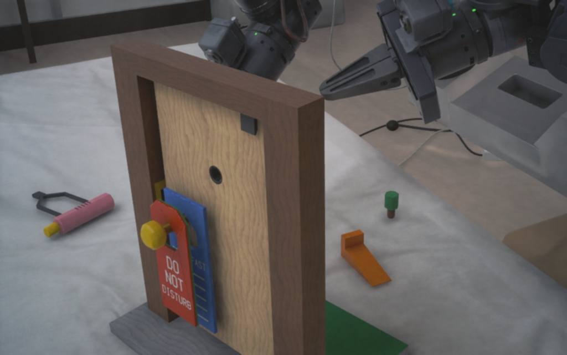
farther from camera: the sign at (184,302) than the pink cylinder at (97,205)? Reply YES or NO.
NO
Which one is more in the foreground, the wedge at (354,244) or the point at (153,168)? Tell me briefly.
Pretty sure it's the point at (153,168).
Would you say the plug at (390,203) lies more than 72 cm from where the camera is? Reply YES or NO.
YES
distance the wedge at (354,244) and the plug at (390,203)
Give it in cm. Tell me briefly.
Somewhere around 9.9 cm.
